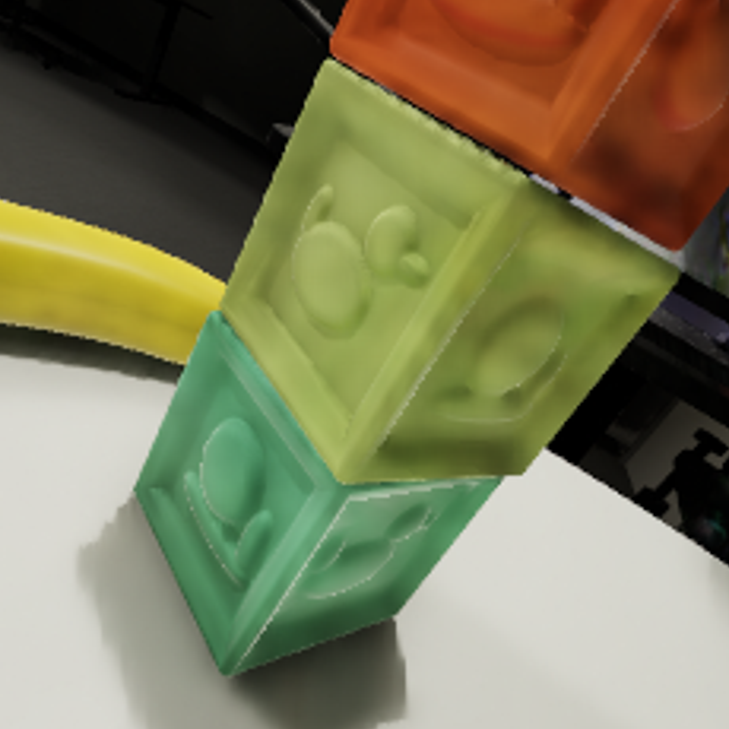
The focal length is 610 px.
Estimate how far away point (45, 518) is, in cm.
13.2
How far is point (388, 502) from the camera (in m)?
0.12
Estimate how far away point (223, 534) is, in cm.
12.5
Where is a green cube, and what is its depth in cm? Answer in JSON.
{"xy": [258, 537], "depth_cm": 11.7}
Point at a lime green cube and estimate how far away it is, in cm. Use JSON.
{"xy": [394, 369], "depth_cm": 8.9}
